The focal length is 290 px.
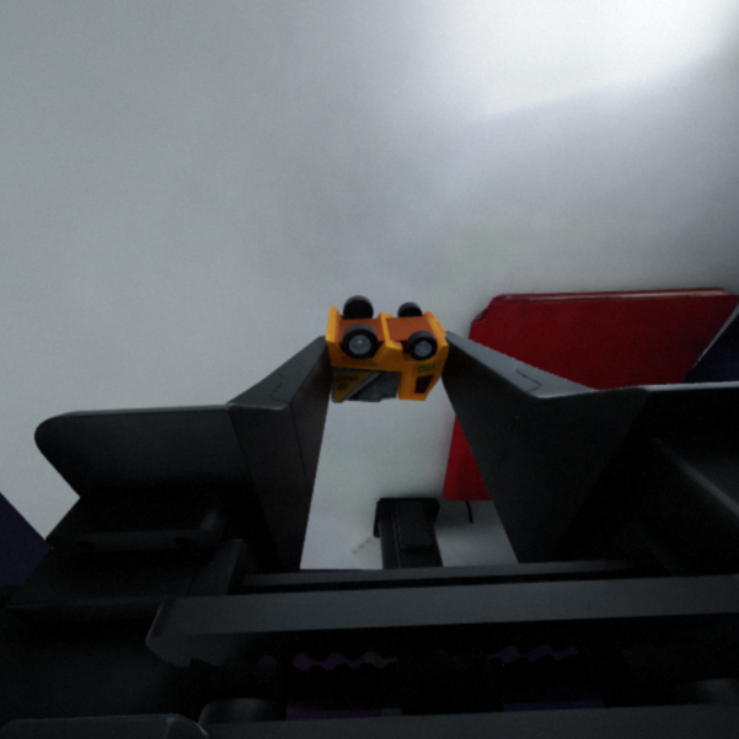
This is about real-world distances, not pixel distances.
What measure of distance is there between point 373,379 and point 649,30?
0.194 m

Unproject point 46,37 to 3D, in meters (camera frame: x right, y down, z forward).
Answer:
(-0.140, -0.144, 0.101)

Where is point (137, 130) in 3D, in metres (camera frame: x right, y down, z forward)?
(-0.115, -0.118, 0.122)

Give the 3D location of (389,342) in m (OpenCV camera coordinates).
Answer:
(0.005, -0.011, 0.099)

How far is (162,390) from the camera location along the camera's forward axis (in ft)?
0.700

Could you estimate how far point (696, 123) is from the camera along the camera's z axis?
0.463 feet

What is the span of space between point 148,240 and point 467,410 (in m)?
0.191

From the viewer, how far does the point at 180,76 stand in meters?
0.113

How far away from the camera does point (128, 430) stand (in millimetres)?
38

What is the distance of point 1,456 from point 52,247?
23.0cm

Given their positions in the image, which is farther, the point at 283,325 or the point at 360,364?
the point at 283,325

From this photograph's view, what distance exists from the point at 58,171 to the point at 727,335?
1.535ft

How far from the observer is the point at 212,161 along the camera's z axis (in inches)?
5.20

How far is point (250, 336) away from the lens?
0.192m

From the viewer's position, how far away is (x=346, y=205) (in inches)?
5.88

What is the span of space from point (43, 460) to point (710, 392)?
412mm

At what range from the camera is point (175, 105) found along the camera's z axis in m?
0.118

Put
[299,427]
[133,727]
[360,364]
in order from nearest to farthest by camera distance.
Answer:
[133,727] < [299,427] < [360,364]

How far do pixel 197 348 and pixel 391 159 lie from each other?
0.172m

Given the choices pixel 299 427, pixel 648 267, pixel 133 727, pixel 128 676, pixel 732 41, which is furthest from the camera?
pixel 648 267

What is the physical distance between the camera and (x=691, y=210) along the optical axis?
16.6 cm

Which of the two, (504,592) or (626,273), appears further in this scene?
(626,273)
